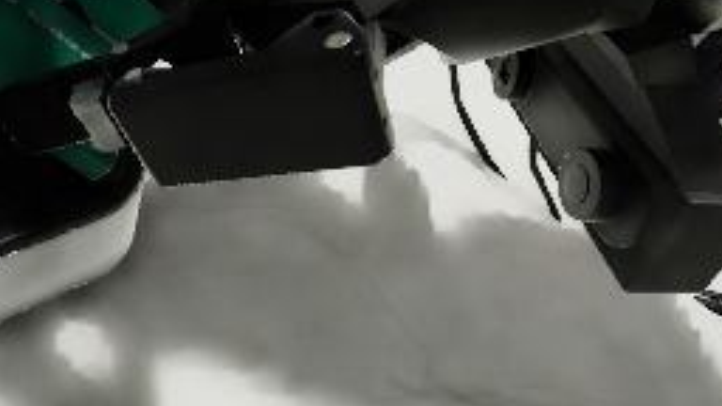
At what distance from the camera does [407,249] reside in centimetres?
28.9

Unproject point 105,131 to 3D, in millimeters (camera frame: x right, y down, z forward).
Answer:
(-64, -18, 137)

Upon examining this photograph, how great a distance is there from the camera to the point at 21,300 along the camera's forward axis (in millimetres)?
172

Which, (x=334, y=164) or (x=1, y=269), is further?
(x=1, y=269)

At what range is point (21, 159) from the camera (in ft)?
0.548

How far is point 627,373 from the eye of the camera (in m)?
0.296

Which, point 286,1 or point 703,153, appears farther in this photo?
point 703,153

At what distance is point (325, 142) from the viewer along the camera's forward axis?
0.396 ft

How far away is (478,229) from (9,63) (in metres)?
0.239

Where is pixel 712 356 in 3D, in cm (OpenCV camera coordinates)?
(15.7, 6.9, 32.9)

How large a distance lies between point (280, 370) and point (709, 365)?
0.213 m

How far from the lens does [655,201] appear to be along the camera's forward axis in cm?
17.6

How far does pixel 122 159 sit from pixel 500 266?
19.4 centimetres

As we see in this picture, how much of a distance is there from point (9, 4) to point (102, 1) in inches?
1.28

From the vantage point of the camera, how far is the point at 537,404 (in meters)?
0.262

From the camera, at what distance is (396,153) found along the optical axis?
336mm

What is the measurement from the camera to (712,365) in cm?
32.5

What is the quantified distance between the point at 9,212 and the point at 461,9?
135 mm

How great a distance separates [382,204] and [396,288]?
50mm

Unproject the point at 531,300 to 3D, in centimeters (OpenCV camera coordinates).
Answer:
(7.4, 4.3, 30.2)
